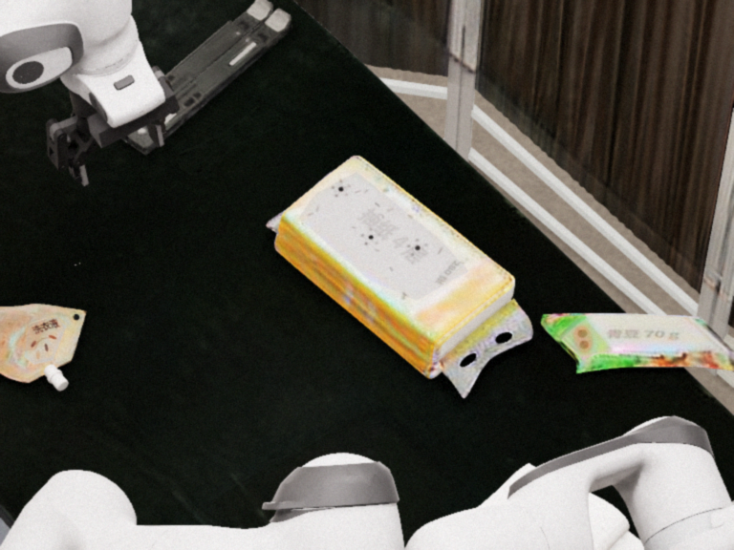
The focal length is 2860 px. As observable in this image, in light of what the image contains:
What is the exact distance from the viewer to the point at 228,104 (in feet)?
11.558

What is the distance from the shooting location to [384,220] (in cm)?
333.7

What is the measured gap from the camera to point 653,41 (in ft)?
12.549

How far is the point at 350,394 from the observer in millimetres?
3267

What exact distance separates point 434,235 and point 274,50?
1.298 ft

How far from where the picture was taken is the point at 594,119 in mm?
4055

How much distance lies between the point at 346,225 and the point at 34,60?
0.609 metres

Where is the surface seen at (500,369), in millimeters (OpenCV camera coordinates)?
(153, 108, 3291)

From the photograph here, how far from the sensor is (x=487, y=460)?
3.215 m

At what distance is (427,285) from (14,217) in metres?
0.514

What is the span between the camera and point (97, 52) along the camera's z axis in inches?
113.62

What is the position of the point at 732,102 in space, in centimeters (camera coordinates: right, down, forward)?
(48.0, -22.6, 375.7)

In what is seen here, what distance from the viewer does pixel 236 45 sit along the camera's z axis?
11.690 feet

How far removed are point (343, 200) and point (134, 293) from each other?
268 mm

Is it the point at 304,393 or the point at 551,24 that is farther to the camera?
the point at 551,24

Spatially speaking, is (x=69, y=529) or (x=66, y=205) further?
(x=66, y=205)

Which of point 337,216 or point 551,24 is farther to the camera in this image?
point 551,24
